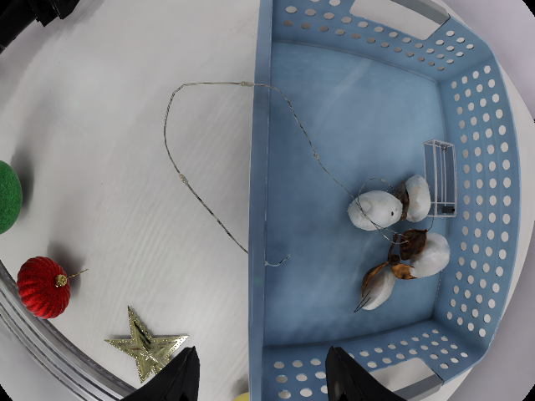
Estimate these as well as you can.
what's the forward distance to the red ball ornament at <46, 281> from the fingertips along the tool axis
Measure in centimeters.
Something like 3.2cm.
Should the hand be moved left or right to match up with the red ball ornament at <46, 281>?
Confirmed: left.
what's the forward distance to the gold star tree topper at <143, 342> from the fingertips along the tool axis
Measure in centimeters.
The gold star tree topper at <143, 342>: 5.4cm.
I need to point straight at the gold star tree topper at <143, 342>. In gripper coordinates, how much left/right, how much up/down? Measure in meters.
It's 0.107m to the left and 0.072m down.
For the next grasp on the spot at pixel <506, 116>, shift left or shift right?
My answer: right.
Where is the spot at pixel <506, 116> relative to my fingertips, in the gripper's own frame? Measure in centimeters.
You'd move 20.1cm to the right, 13.0cm up and 5.1cm forward.
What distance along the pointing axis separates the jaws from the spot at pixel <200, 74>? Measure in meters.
It's 0.119m.
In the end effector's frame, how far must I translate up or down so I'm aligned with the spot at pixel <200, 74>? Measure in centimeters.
It's 14.8cm up.
